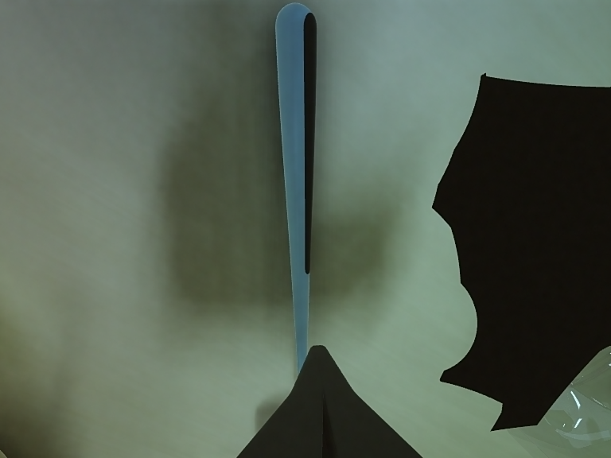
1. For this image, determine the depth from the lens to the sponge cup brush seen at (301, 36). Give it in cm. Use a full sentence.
The sponge cup brush seen at (301, 36) has a depth from the camera of 11.4 centimeters.
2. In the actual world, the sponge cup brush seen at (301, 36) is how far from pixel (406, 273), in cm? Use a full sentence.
Measured point to point, the sponge cup brush seen at (301, 36) and pixel (406, 273) are 11.3 centimeters apart.
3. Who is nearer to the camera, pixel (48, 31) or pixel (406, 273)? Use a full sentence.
Of pixel (48, 31) and pixel (406, 273), the shallower in depth is pixel (48, 31).
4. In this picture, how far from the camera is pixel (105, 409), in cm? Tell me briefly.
The range from the camera to pixel (105, 409) is 17.9 centimeters.
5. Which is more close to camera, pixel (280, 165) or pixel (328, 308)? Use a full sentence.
Comparing pixel (280, 165) and pixel (328, 308), the smaller distance from the camera belongs to pixel (280, 165).
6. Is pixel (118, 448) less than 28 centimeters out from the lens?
yes
